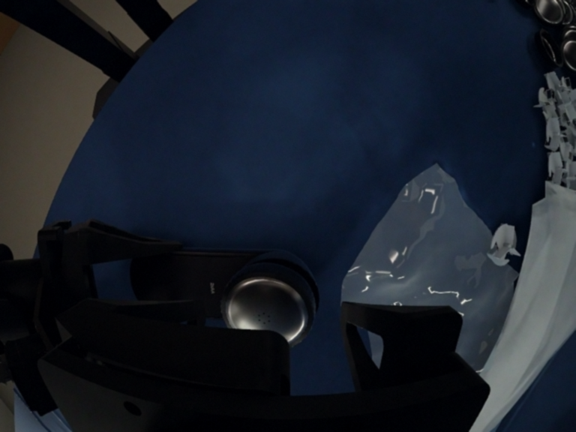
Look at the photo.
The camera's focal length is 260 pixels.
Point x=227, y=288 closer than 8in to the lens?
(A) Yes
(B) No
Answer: A
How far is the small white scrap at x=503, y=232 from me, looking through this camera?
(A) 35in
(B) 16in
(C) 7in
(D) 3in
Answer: C
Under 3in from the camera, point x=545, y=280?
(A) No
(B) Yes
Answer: A
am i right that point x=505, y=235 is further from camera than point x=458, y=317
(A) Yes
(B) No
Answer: A
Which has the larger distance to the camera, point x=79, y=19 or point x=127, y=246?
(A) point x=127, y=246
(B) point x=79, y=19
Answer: B
